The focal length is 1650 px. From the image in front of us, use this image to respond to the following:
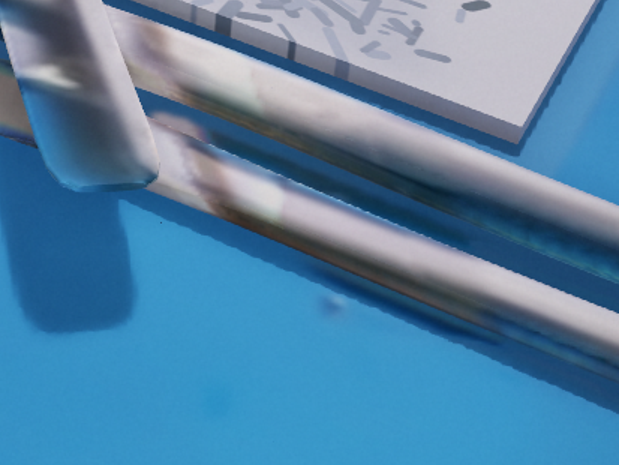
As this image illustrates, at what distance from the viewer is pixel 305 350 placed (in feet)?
0.51

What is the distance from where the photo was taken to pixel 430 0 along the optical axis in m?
0.20

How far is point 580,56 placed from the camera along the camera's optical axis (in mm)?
195

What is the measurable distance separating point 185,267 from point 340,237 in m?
0.01

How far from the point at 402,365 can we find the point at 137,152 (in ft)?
0.10

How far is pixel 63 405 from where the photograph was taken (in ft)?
0.48

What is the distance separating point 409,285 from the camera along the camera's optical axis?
0.16 meters

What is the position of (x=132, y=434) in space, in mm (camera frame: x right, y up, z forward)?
(-15, -18, 146)

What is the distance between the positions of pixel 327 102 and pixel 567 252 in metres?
0.03

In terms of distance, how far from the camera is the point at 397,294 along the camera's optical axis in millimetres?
162

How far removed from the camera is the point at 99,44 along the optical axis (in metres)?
0.17

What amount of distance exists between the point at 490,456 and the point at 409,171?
0.111 ft

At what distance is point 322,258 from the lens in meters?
0.16

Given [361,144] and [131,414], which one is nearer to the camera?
[131,414]

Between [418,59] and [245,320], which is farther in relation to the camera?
[418,59]

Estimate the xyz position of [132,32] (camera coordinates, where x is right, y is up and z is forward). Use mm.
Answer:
(-19, 21, 178)
